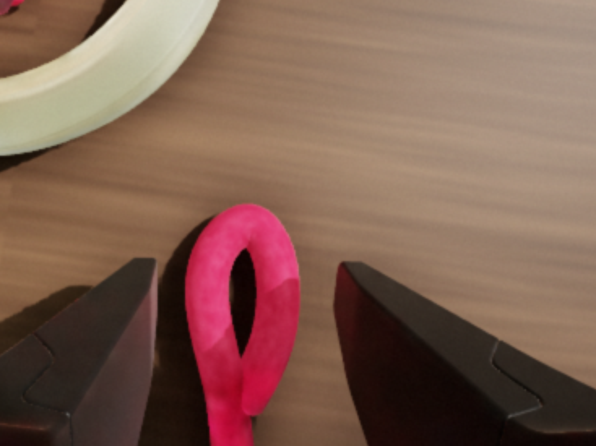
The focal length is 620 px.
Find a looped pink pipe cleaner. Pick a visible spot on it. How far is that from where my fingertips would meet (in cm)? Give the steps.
Where the fingertips would meet: pixel (246, 287), depth ≈ 11.1 cm
Looped pink pipe cleaner: pixel (231, 394), depth ≈ 11.4 cm
Ahead = object depth − fingertip depth = 11.4 − 11.1 = 0.3 cm
Right of the fingertips ≈ -0.3 cm
Down from the fingertips ≈ 2.0 cm
Straight-line distance = √(ahead² + right² + down²) = √(0.3² + (-0.3)² + 2.0²) = 2.0 cm
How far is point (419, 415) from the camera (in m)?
0.076
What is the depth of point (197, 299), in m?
0.114
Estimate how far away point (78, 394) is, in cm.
6.1
